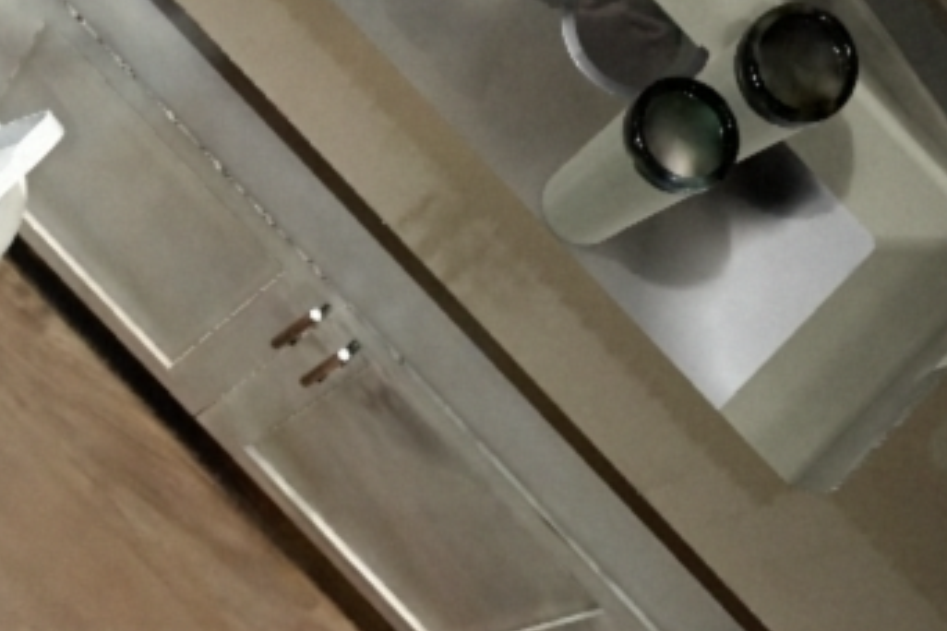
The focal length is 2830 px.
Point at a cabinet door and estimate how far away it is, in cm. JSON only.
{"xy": [372, 474], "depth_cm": 270.9}
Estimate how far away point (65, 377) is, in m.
3.074
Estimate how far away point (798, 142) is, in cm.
250.8
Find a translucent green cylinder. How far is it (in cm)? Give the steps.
Position in the image: (657, 170)
Opposite edges: (604, 128), (675, 203)
Size in the image = √((675 - 604)² + (203 - 128)²) = 103 px
True size ≈ 8.5 cm
Depth = focal length × true size / size in the image = 2830 × 8.5 / 103 = 233.5 cm
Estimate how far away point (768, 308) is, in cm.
248.4
